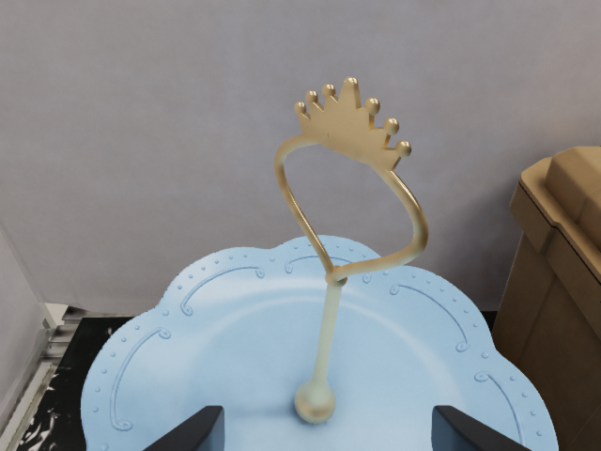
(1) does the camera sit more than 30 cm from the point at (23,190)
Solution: yes
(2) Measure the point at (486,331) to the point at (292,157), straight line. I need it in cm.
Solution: ~22.0 cm
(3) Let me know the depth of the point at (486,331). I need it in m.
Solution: Roughly 0.171 m from the viewpoint.
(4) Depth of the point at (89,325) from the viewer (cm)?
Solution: Maybe 44.2 cm.
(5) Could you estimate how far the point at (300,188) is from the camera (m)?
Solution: About 0.366 m from the camera.
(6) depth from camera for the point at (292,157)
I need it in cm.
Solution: 35.0 cm, roughly.
